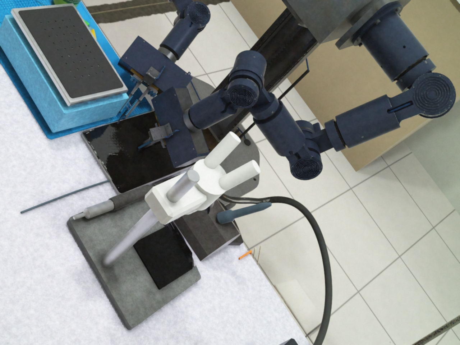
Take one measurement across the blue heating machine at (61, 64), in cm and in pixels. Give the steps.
Real size ~ 27.5 cm
Edges: (27, 7), (96, 121)
Apparent size = sqrt((96 - 27)**2 + (121 - 7)**2) = 133 px
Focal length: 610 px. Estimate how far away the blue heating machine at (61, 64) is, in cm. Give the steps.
Depth = focal length * real size / apparent size = 610 * 27.5 / 133 = 126.1 cm
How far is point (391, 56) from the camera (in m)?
1.364
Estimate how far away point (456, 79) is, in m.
2.724
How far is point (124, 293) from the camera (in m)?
1.169
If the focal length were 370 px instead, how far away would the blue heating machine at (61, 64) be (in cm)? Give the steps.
Depth = focal length * real size / apparent size = 370 * 27.5 / 133 = 76.5 cm
